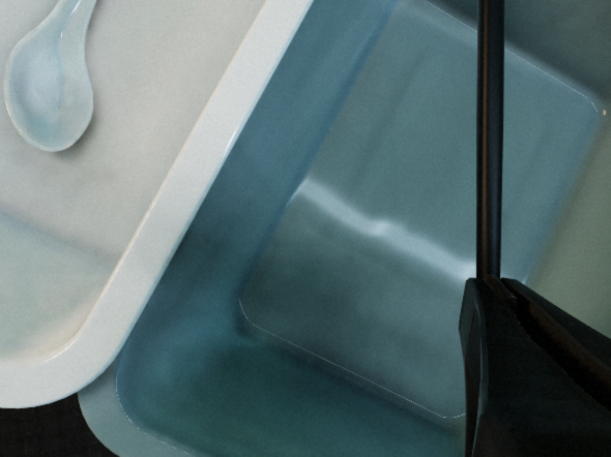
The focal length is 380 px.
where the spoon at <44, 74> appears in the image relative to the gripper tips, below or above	above
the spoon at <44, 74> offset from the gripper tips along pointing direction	11 cm
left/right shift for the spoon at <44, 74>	left 21 cm
